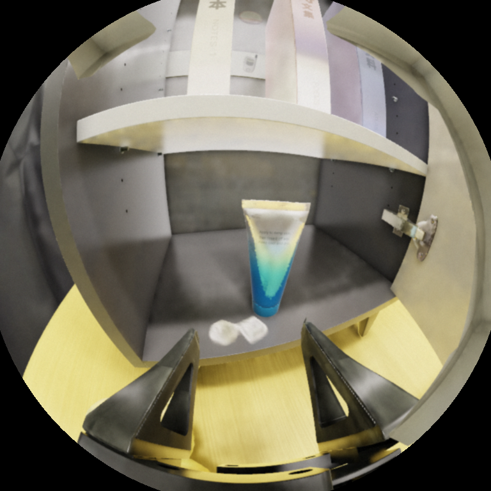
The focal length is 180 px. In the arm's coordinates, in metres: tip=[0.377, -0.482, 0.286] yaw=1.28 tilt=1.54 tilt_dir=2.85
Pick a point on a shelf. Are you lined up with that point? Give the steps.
Shelf: at (247, 127)
Where the gripper would land if lowered straight down: (245, 406)
Gap right in the image ≈ -0.003 m
Gap up in the image ≈ 0.072 m
Image right, in the arm's axes = (cos(yaw), sin(yaw)) = (cos(1.28), sin(1.28)) = (0.287, 0.958)
Image up, in the arm's axes = (-sin(yaw), cos(yaw)) = (-0.958, 0.287)
Move = gap right × image right + gap up × image up = -0.003 × (0.287, 0.958) + 0.072 × (-0.958, 0.287) = (-0.070, 0.018) m
New position = tip + move = (0.377, -0.482) + (-0.070, 0.018) = (0.307, -0.464) m
Length of the move = √((-0.070)² + 0.018²) = 0.072 m
Lined up (within 0.02 m)? 0.072 ≥ 0.02, so no
